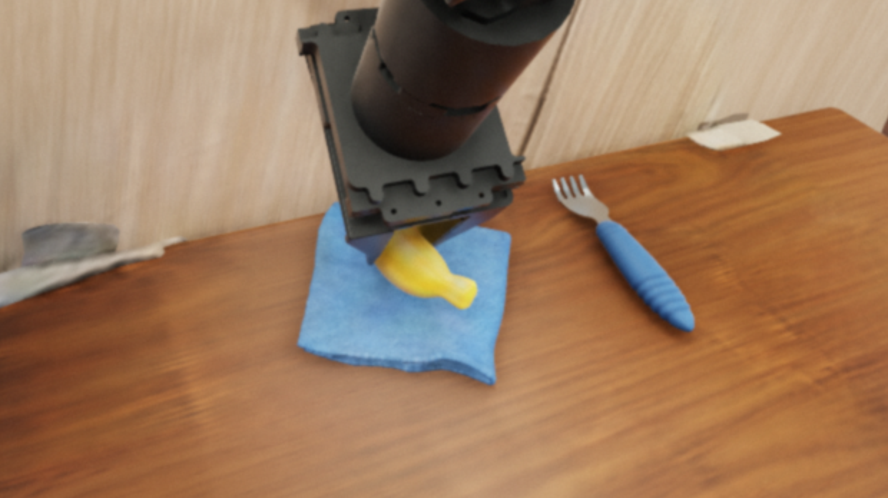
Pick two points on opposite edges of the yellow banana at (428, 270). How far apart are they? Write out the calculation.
True span ≈ 2.4 cm
Opposite edges: (408, 293), (441, 257)
Apparent span = √((441 − 408)² + (293 − 257)²) = 49 px
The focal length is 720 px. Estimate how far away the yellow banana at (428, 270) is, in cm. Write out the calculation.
Depth = focal length × true span ÷ apparent span = 720 × 2.4 ÷ 49 = 35.3 cm
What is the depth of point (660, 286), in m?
0.400
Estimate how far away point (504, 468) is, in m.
0.317
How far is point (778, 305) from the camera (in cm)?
41.2
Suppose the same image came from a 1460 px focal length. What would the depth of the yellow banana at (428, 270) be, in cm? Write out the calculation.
Depth = focal length × true span ÷ apparent span = 1460 × 2.4 ÷ 49 = 71.5 cm
